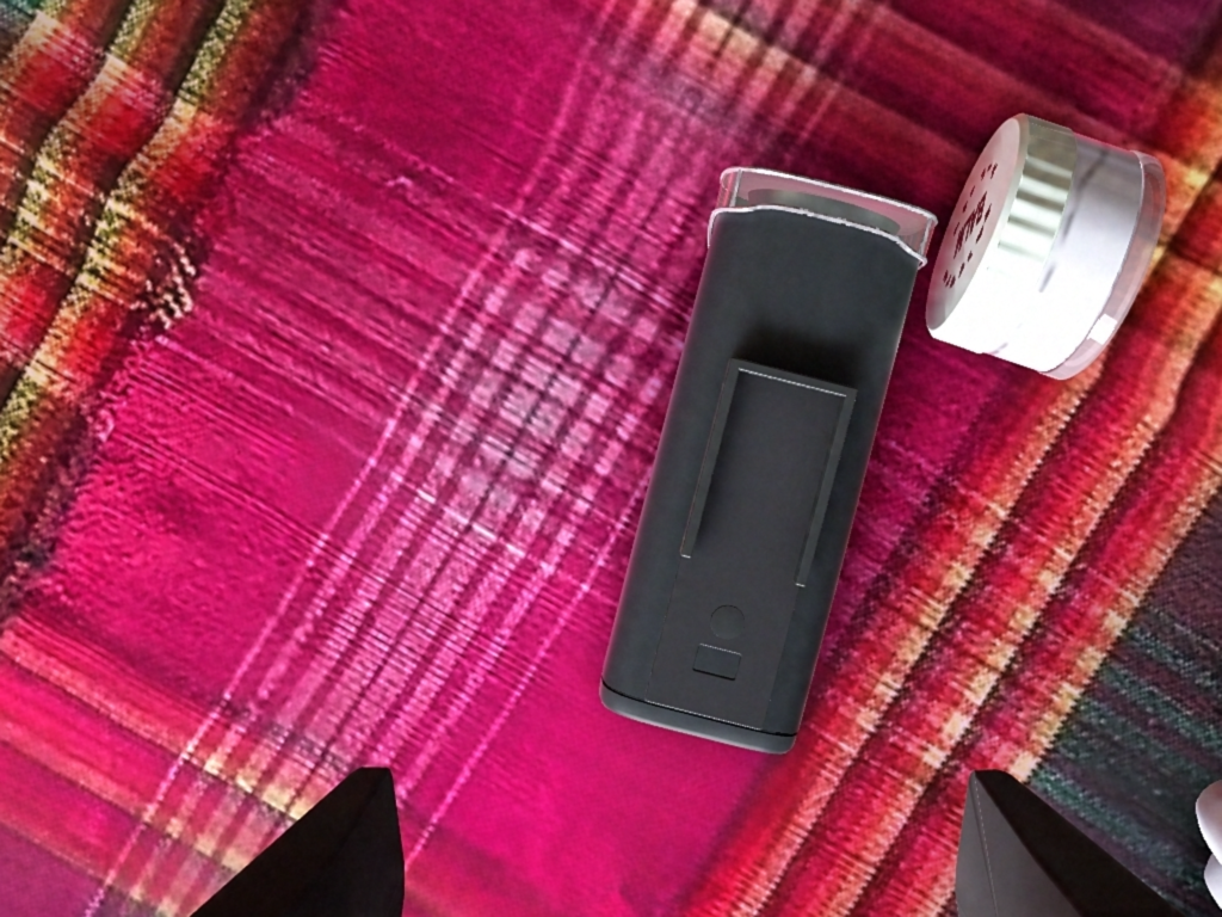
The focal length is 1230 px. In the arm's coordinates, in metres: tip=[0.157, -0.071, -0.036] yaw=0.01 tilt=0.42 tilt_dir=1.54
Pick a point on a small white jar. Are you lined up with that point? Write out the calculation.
Small white jar: pixel (1122, 213)
Spot straight below the gripper: (667, 714)
Offset right in the picture ≈ 0.050 m
Offset up in the picture ≈ 0.058 m
Picture right, in the arm's axes = (cos(yaw), sin(yaw)) = (cos(0.01), sin(0.01)) = (1.000, 0.010)
Picture up, in the arm's axes = (-sin(yaw), cos(yaw)) = (-0.010, 1.000)
Move = offset right · picture right + offset up · picture up = 0.050 · (1.000, 0.010) + 0.058 · (-0.010, 1.000) = (0.049, 0.059) m
Goal = tip + move = (0.157, -0.071) + (0.049, 0.059) = (0.206, -0.012) m
Distance to move = √(0.049² + 0.059²) = 0.077 m
Lined up (within 0.02 m)? 0.077 ≥ 0.02, so no
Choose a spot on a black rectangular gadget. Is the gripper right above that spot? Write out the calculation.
Black rectangular gadget: pixel (707, 623)
Spot straight below the gripper: (667, 714)
Offset right in the picture ≈ 0.005 m
Offset up in the picture ≈ 0.011 m
Picture right, in the arm's axes = (cos(yaw), sin(yaw)) = (cos(0.01), sin(0.01)) = (1.000, 0.010)
Picture up, in the arm's axes = (-sin(yaw), cos(yaw)) = (-0.010, 1.000)
Move = offset right · picture right + offset up · picture up = 0.005 · (1.000, 0.010) + 0.011 · (-0.010, 1.000) = (0.005, 0.011) m
Goal = tip + move = (0.157, -0.071) + (0.005, 0.011) = (0.162, -0.060) m
Distance to move = √(0.005² + 0.011²) = 0.012 m
Lined up (within 0.02 m)? 0.012 < 0.02, so yes
